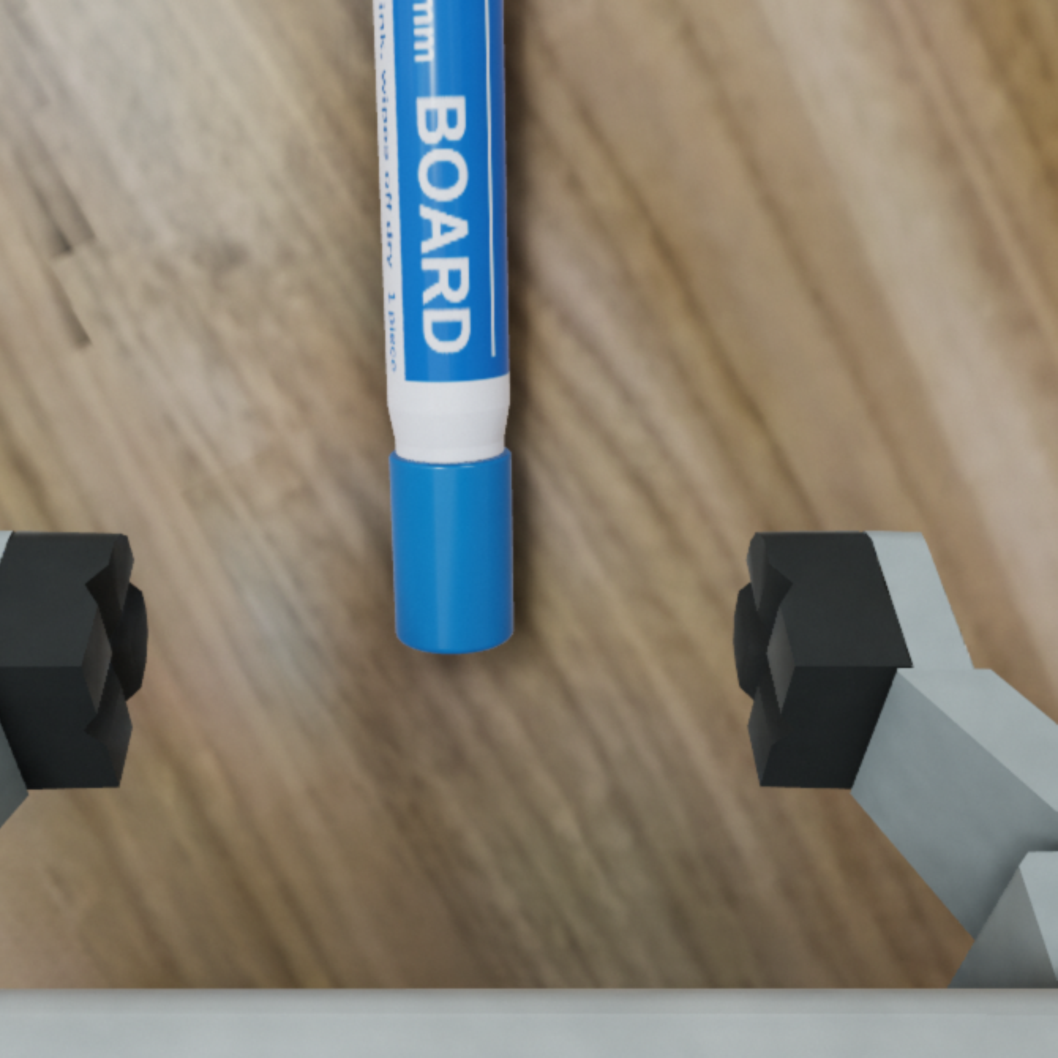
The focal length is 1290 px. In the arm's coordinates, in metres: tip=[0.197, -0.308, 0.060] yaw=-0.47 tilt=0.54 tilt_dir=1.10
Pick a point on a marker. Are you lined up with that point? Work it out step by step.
Marker: pixel (439, 352)
Spot straight below the gripper: (444, 449)
Offset right in the image ≈ 0.000 m
Offset up in the image ≈ 0.013 m
Image right, in the arm's axes = (cos(yaw), sin(yaw)) = (cos(-0.47), sin(-0.47)) = (0.892, -0.453)
Image up, in the arm's axes = (-sin(yaw), cos(yaw)) = (0.453, 0.892)
Move = offset right × image right + offset up × image up = 0.000 × (0.892, -0.453) + 0.013 × (0.453, 0.892) = (0.006, 0.012) m
Goal = tip + move = (0.197, -0.308) + (0.006, 0.012) = (0.203, -0.296) m
Distance to move = √(0.006² + 0.012²) = 0.013 m
Lined up (within 0.02 m)? 0.013 < 0.02, so yes
